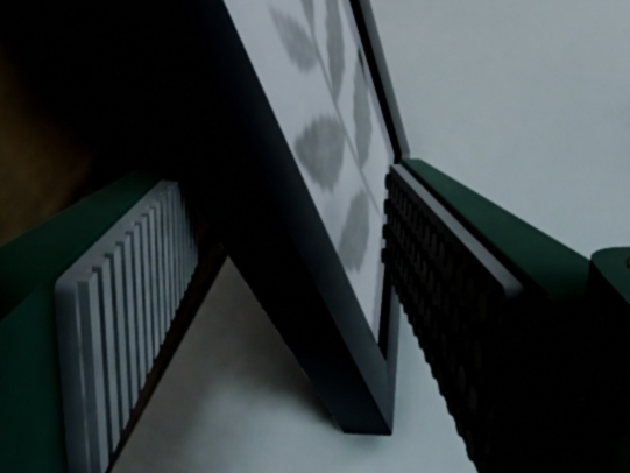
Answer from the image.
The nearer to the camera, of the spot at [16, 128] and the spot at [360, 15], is the spot at [16, 128].
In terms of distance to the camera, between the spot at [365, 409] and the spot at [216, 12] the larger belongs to the spot at [365, 409].
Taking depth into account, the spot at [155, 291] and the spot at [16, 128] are 5cm apart.
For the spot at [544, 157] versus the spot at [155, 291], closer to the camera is the spot at [155, 291].
